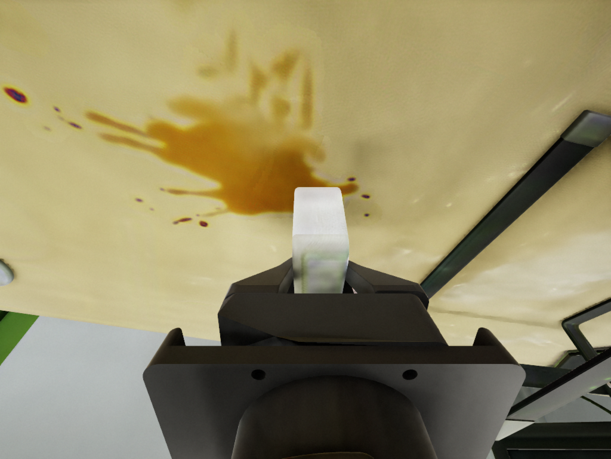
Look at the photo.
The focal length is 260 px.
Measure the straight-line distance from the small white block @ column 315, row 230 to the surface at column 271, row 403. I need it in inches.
3.1 in or so.
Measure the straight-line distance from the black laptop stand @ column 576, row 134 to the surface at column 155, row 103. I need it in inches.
10.4 in or so.
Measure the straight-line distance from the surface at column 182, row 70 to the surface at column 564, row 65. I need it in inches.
8.3 in or so.
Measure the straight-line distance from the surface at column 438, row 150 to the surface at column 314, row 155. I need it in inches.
3.4 in or so.
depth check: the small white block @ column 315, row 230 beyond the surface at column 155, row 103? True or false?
false
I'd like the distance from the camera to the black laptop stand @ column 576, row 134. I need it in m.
The camera is 0.162 m from the black laptop stand @ column 576, row 134.
